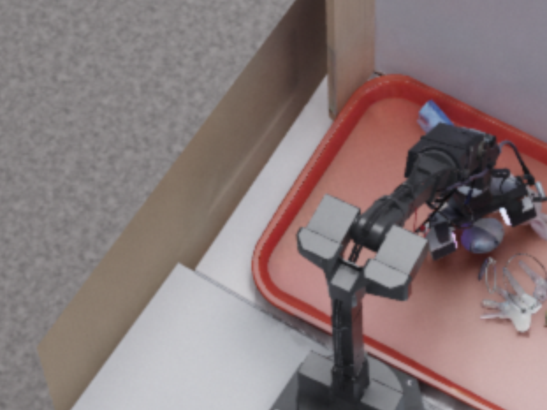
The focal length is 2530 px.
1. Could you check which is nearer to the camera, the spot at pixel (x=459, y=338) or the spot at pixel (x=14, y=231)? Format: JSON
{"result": "spot at pixel (x=459, y=338)"}
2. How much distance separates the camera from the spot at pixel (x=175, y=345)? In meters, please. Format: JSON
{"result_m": 2.57}
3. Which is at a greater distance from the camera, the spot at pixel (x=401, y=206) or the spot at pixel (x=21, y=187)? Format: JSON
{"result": "spot at pixel (x=21, y=187)"}
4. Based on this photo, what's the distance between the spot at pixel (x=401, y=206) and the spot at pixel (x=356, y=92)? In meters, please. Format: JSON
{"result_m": 0.46}
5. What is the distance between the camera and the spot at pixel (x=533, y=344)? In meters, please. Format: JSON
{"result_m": 2.55}
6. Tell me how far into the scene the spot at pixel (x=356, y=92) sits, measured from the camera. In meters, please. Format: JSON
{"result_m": 2.67}
